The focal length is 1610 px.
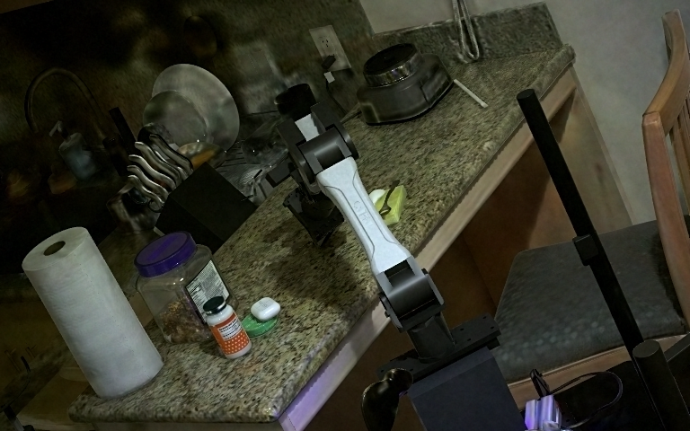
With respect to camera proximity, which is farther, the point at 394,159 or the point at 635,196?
the point at 635,196

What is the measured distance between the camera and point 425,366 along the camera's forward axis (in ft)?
8.059

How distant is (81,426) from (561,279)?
0.981 meters

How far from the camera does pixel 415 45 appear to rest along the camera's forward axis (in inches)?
140.74

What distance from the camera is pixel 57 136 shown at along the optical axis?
441.3cm

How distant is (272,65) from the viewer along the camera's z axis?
3.838 meters

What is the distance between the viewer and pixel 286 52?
3.789m

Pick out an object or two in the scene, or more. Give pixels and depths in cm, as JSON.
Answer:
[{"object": "white paper towel roll", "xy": [98, 333], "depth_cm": 279.6}, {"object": "knife handle", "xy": [154, 173], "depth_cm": 341.0}, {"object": "dark grey round appliance", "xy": [405, 74], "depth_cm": 337.6}]

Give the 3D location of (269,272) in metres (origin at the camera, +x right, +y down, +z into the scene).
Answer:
(-0.143, 0.107, 3.035)

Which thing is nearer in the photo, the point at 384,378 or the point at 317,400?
the point at 384,378

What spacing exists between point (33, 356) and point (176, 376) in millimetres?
1252

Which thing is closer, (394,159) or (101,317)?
(101,317)

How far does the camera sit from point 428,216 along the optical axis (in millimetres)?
2958

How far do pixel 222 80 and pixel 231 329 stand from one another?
4.292 feet

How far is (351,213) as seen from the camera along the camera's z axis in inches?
98.01

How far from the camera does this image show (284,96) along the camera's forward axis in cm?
358.3

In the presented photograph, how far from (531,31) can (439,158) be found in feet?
1.373

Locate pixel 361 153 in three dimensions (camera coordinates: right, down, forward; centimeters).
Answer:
(3.5, -13.0, 335.0)
